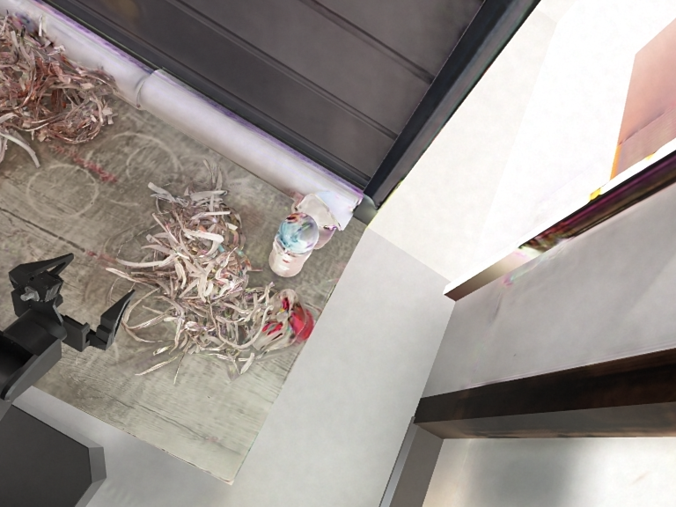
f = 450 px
Operator: Along the optical axis, what's the offset from the spot at pixel (177,2) to the white roll at (266,154)?
Robot: 14.5 cm.
Operator: The spot at pixel (6,7) and the spot at pixel (285,47): which of them is farther from the lens?
Robot: The spot at pixel (6,7).
Operator: How far from the camera would you say the spot at pixel (206,165) is?
Robot: 98.6 cm.
